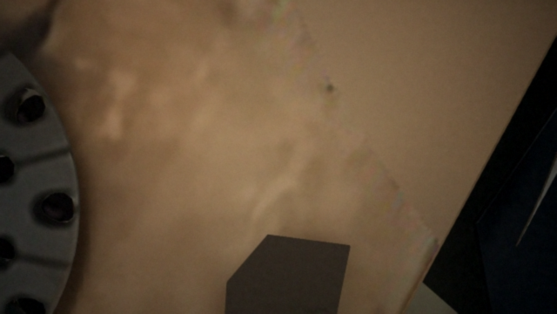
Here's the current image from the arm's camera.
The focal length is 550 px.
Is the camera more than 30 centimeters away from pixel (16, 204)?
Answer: Nope.
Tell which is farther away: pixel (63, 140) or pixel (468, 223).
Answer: pixel (468, 223)
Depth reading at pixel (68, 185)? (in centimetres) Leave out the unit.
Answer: 16.2
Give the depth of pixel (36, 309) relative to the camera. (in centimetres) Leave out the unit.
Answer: 17.4
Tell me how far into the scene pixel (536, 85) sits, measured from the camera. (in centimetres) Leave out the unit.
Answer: 44.3
